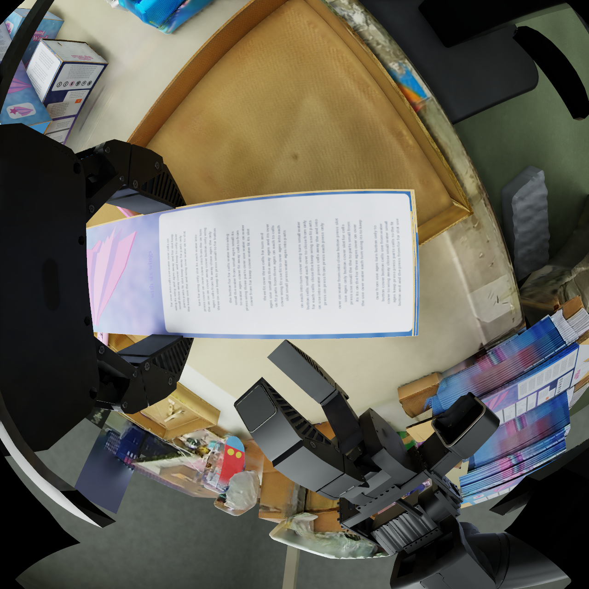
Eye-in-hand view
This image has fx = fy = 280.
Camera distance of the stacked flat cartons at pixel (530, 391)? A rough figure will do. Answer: 41cm
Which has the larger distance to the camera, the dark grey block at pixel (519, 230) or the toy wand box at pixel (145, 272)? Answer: the dark grey block
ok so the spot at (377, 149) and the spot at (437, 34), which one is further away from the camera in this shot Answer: the spot at (437, 34)
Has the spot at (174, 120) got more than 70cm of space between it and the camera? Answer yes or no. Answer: no
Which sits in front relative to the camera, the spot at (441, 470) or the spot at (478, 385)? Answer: the spot at (441, 470)
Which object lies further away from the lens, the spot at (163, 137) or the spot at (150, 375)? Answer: the spot at (163, 137)
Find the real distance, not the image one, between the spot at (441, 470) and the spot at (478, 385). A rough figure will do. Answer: 38cm
